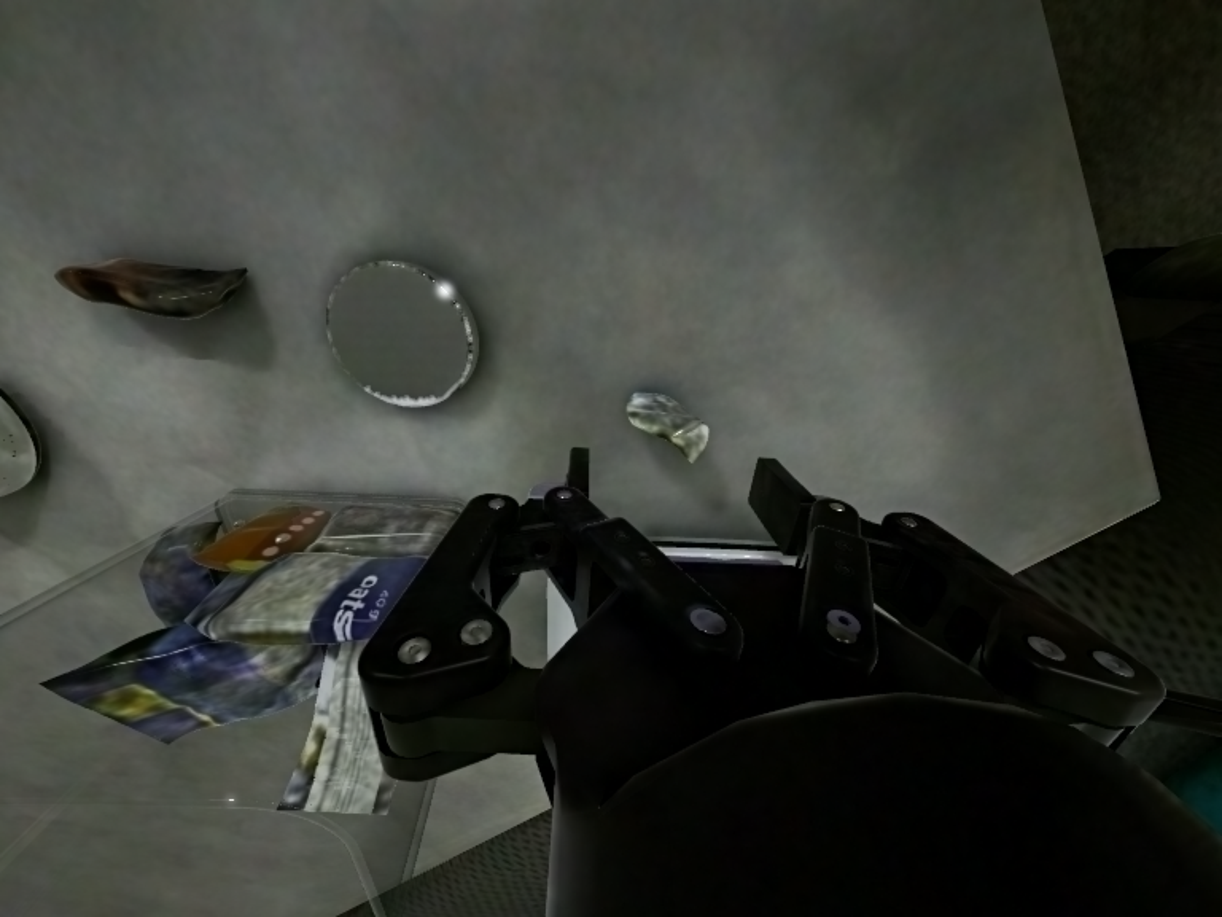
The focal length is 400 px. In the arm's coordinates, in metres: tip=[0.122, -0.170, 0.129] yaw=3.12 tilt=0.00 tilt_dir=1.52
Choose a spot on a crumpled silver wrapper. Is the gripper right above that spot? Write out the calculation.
Crumpled silver wrapper: at (686, 432)
Spot straight below the gripper: (653, 424)
Error right in the picture ≈ 0.008 m
Error up in the picture ≈ 0.012 m
Picture right, in the arm's axes = (cos(yaw), sin(yaw)) = (cos(3.12), sin(3.12)) = (-1.000, 0.022)
Picture up, in the arm's axes = (-sin(yaw), cos(yaw)) = (-0.022, -1.000)
Move = error right × picture right + error up × picture up = 0.008 × (-1.000, 0.022) + 0.012 × (-0.022, -1.000) = (-0.008, -0.012) m
Goal = tip + move = (0.122, -0.170) + (-0.008, -0.012) = (0.114, -0.182) m
Length of the move = √((-0.008)² + (-0.012)²) = 0.014 m
Lined up (within 0.02 m)? 0.014 < 0.02, so yes
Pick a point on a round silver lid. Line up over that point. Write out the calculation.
Round silver lid: at (385, 349)
Spot straight below the gripper: (653, 424)
Error right in the picture ≈ -0.128 m
Error up in the picture ≈ 0.033 m
Picture right, in the arm's axes = (cos(yaw), sin(yaw)) = (cos(3.12), sin(3.12)) = (-1.000, 0.022)
Picture up, in the arm's axes = (-sin(yaw), cos(yaw)) = (-0.022, -1.000)
Move = error right × picture right + error up × picture up = -0.128 × (-1.000, 0.022) + 0.033 × (-0.022, -1.000) = (0.127, -0.036) m
Goal = tip + move = (0.122, -0.170) + (0.127, -0.036) = (0.249, -0.206) m
Length of the move = √(0.127² + (-0.036)²) = 0.132 m
Lined up before moving (within 0.02 m)? 0.132 ≥ 0.02, so no
